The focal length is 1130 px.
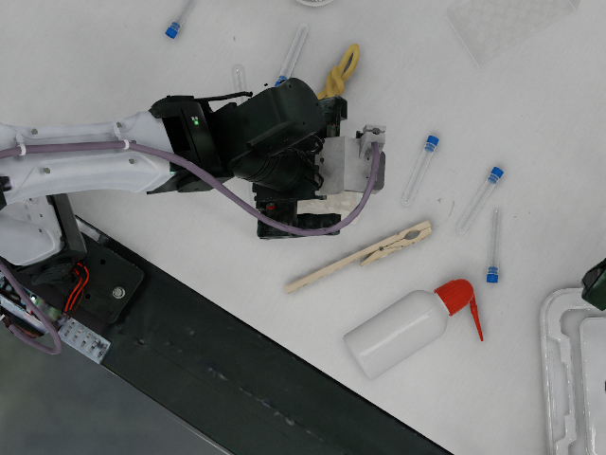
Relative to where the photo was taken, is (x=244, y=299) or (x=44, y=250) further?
(x=244, y=299)

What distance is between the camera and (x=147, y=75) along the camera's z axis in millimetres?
1325

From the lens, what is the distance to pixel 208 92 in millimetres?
1317

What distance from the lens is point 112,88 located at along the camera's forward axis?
4.346 ft

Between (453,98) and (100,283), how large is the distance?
0.453 metres

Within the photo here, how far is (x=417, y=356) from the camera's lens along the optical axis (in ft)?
4.109

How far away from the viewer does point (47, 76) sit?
133.2 cm

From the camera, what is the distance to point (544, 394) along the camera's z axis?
4.041 ft

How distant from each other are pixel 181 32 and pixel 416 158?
0.314 meters

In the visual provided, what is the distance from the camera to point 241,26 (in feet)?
4.355

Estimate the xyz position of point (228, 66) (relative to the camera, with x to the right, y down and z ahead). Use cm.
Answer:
(-8.7, -18.8, 132.0)

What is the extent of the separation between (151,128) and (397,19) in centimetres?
43.4

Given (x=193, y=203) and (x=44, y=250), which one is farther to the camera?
(x=193, y=203)

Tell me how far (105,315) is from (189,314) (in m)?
0.094

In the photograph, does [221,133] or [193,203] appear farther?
[193,203]

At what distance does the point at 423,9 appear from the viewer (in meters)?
1.317

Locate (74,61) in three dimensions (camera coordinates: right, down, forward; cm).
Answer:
(-27.0, -19.6, 133.3)
